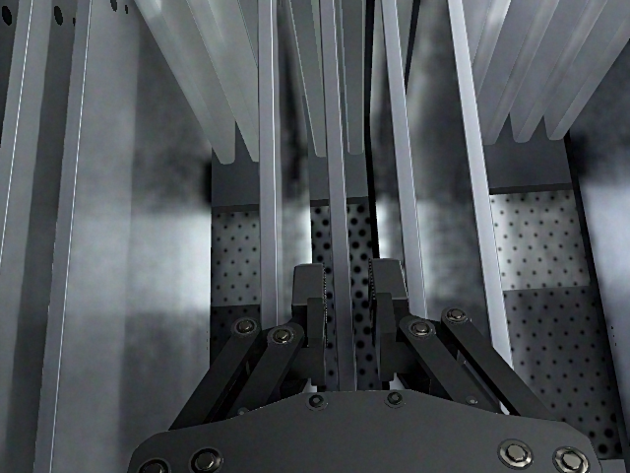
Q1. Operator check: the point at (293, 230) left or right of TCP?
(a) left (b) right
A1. (a) left

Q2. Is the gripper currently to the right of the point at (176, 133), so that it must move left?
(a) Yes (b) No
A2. (a) Yes

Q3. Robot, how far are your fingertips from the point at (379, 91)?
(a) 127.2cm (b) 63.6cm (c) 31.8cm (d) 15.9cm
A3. (d) 15.9cm

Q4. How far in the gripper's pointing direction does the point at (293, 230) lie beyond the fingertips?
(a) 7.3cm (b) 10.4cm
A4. (a) 7.3cm

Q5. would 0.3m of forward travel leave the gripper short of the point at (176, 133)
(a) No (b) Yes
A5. (a) No

